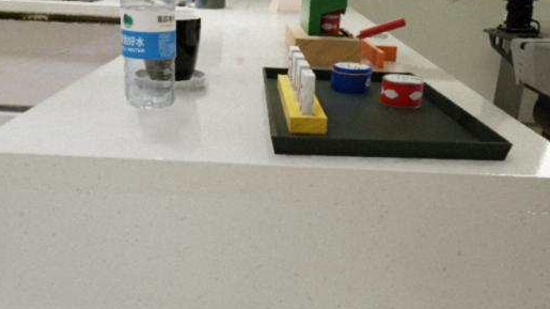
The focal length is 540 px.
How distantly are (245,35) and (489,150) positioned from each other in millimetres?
901

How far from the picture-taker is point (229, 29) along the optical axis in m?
1.45

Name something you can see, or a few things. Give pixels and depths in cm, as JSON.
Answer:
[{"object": "yellow bar", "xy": [291, 108], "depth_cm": 61.5}, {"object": "tuna can", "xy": [405, 88], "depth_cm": 69.9}, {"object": "clear water bottle", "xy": [153, 64], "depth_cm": 63.8}]

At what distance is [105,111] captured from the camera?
0.65 meters

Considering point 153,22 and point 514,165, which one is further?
point 153,22

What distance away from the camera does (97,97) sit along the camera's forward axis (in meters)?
0.71

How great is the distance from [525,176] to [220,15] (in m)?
1.42

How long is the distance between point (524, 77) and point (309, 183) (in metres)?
0.85

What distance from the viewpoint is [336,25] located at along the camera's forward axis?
1.02 meters

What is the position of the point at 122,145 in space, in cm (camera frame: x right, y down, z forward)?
(-15.1, -0.8, 53.7)

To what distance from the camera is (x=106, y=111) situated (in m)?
0.65

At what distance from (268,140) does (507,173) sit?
9.39 inches

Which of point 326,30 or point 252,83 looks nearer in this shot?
point 252,83

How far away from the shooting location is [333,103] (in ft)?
2.37

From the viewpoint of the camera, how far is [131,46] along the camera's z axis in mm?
630

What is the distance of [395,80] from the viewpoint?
702 millimetres

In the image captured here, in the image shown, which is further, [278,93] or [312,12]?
[312,12]

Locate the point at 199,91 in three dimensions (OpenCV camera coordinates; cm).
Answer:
(-10.8, -8.9, 76.8)
